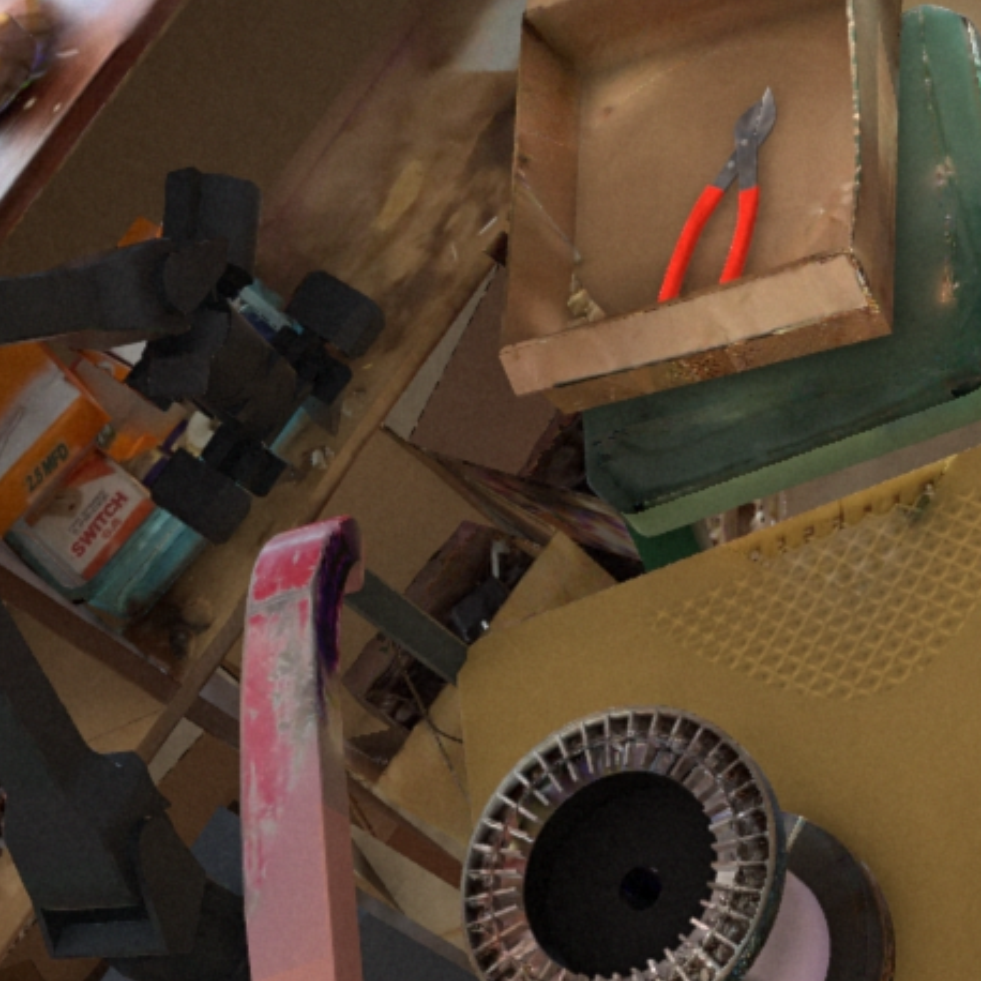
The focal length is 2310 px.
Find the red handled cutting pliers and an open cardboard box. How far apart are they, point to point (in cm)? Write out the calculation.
Red handled cutting pliers: pixel (748, 131), depth ≈ 141.5 cm
Open cardboard box: pixel (701, 43), depth ≈ 147.7 cm
Gap across the image ≈ 7.0 cm
Depth gap = 147.7 − 141.5 = 6.2 cm
Straight-line distance = √(gap across the image² + depth gap²) = √(7.0² + 6.2²) = 9.4 cm
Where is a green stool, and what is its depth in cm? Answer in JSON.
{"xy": [956, 249], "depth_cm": 130.4}
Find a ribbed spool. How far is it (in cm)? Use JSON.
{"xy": [652, 870], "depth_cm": 107.8}
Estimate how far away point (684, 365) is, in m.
1.343
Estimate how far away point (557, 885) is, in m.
1.092
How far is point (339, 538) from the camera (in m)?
1.208
